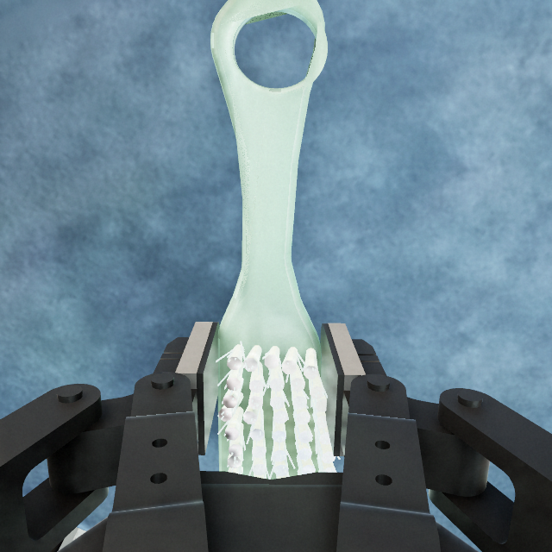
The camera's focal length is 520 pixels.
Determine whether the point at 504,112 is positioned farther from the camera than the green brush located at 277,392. yes
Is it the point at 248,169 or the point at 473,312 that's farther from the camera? Comparing the point at 248,169 with the point at 473,312, the object at greater depth is the point at 473,312.
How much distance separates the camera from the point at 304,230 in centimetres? The point at 304,230 lies at roughly 18.7 centimetres from the camera.
